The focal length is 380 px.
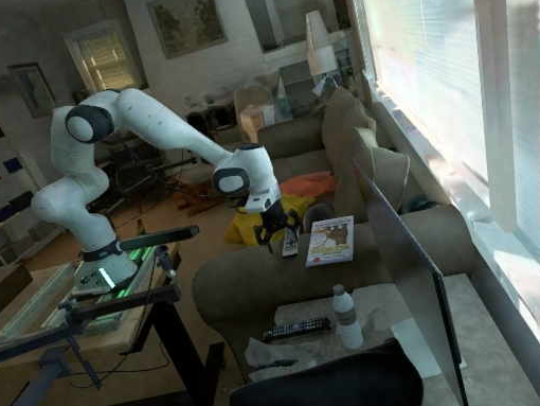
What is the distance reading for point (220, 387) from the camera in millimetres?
1813

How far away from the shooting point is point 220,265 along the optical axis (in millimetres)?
1373

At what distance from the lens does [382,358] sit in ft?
2.591

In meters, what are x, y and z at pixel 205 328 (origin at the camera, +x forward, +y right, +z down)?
(2.244, -0.369, 0.726)

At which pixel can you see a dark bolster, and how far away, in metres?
[384, 388], 0.741 metres

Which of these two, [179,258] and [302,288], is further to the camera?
[179,258]

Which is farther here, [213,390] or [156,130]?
[213,390]

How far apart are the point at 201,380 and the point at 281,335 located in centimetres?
61.3

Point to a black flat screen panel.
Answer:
(426,351)

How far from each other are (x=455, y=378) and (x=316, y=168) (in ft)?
7.132

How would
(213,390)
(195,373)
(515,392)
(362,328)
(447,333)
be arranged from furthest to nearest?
(213,390) → (195,373) → (362,328) → (515,392) → (447,333)

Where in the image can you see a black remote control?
(303, 329)

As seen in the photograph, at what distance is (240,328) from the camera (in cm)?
150.7

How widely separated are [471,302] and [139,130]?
3.406 ft

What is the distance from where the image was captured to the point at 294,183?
225.2cm

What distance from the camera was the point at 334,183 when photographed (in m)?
2.193

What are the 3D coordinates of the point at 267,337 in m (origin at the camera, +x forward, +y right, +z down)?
(1.151, -0.006, 0.404)

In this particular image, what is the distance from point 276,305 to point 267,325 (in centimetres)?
21.5

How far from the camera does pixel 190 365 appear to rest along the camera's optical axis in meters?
1.495

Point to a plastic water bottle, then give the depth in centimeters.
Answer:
[351,338], 101.7 centimeters

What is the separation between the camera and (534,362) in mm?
1008
